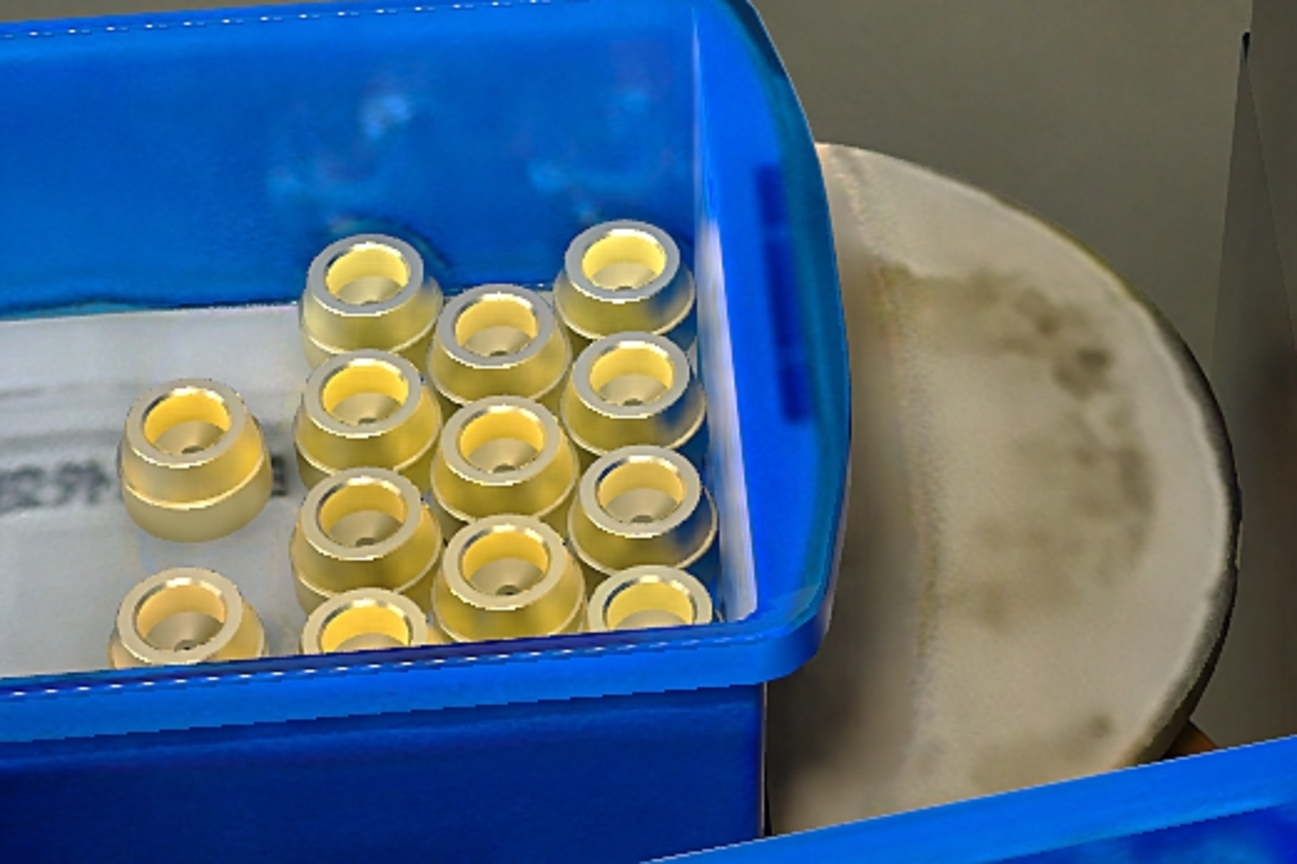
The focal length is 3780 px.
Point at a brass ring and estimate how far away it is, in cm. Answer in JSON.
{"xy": [182, 446], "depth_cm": 101.9}
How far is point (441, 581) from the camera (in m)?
0.971
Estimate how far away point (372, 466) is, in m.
1.009
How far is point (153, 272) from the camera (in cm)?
106.7
